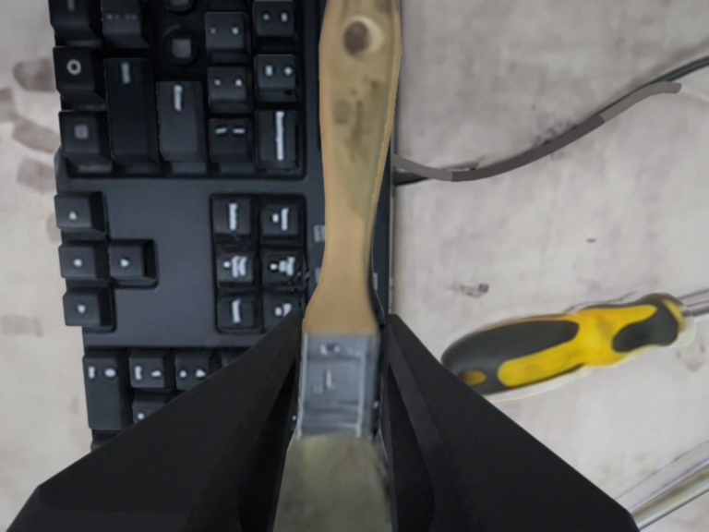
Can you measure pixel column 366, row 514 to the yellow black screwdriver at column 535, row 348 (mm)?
Looks like 90 mm.
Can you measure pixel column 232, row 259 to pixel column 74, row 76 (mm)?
Looks like 91 mm.
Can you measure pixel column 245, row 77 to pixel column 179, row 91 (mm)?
Looks like 26 mm.
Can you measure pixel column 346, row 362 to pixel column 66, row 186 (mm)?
Looks like 140 mm.
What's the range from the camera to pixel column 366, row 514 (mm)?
I'd estimate 120 mm.
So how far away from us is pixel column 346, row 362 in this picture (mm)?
It's roughly 116 mm from the lens.
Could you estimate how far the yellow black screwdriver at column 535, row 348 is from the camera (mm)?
157 mm, roughly.
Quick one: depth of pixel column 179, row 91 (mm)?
About 149 mm from the camera.
